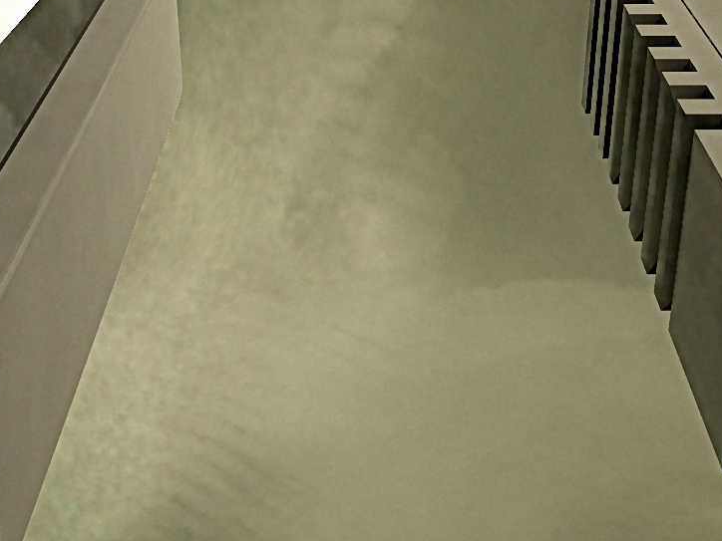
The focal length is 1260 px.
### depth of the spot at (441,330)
Roughly 6.9 inches.

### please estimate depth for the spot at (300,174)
Roughly 6.6 inches.

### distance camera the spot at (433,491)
Roughly 7.4 inches.

